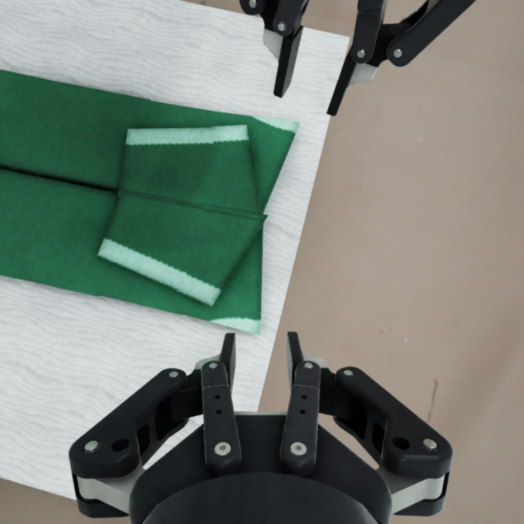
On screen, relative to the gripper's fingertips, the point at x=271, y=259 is higher.
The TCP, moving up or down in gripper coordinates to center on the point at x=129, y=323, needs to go 0.4 inches down.
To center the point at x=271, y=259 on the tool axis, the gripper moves 0.3 inches to the right and 1.4 inches up.
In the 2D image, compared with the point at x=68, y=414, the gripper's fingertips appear higher.
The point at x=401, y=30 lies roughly 7.6 inches from the fingertips.
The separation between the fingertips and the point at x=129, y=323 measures 4.6 inches.
